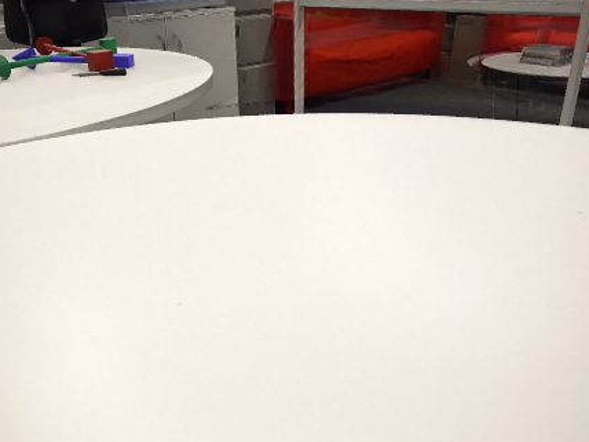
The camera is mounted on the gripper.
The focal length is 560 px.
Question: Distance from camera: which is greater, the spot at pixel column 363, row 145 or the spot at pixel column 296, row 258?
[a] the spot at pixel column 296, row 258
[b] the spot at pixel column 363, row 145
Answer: b

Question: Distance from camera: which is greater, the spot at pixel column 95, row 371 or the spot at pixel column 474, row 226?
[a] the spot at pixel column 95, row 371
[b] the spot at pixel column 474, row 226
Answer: b

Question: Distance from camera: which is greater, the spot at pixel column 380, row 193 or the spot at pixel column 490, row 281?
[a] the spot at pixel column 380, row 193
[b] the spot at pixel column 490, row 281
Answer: a

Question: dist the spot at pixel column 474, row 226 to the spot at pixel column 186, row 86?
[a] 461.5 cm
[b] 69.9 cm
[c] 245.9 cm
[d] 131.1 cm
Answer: b

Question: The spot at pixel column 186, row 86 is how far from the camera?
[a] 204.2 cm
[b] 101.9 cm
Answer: b

